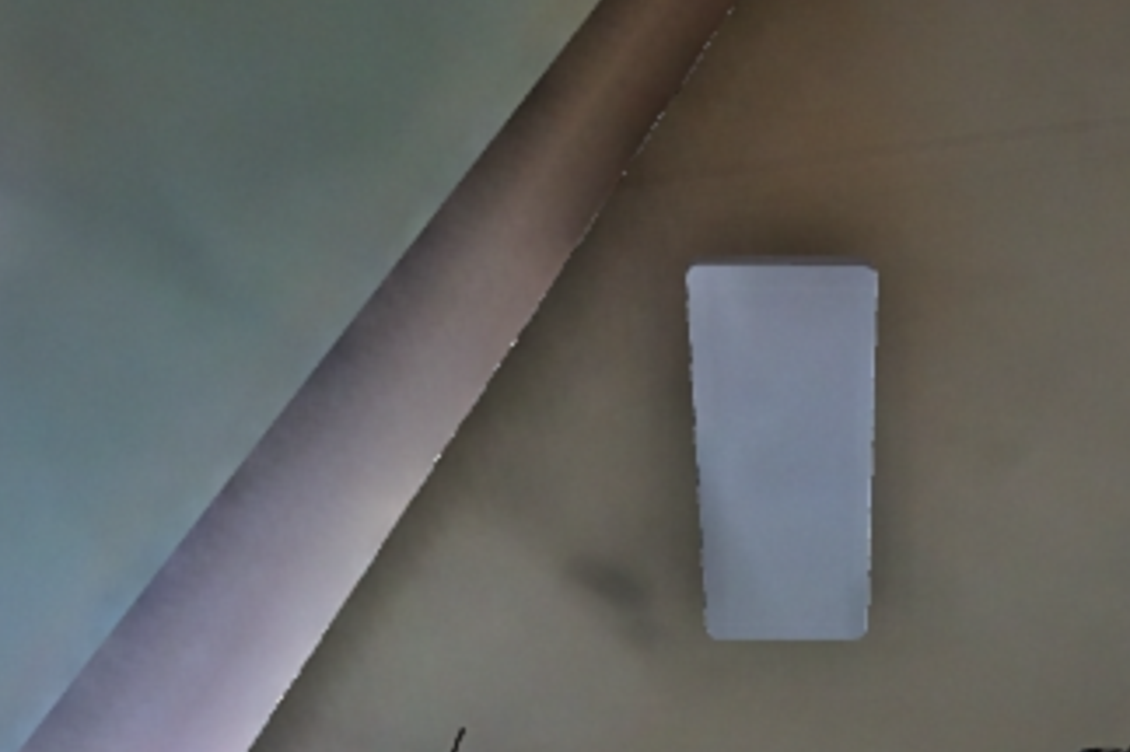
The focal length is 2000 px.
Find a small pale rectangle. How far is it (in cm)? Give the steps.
Pixel: (778, 484)
Edges: (696, 447), (870, 447)
Apparent size = 870 - 696 = 174 px
Real size: about 1.2 cm
Depth = focal length * real size / apparent size = 2000 * 1.2 / 174 = 13.8 cm
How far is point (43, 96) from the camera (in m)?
0.112
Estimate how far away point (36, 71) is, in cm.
11.1
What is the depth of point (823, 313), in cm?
13.2
